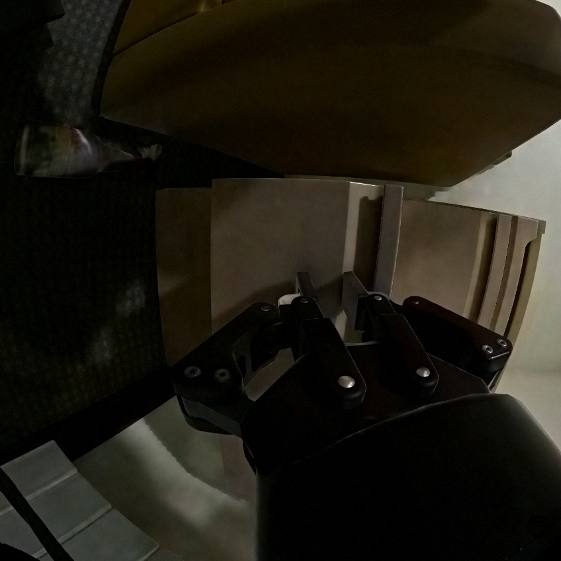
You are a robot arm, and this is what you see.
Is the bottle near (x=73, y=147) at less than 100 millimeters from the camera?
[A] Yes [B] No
B
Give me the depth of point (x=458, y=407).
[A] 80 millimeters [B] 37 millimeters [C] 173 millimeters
B
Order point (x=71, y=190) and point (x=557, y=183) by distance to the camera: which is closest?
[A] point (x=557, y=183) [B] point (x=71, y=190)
B
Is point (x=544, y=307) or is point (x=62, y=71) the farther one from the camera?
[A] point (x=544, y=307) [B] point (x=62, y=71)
A
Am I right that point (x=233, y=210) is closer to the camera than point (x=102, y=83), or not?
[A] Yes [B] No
A
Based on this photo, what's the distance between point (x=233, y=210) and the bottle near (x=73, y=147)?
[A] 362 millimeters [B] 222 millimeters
A
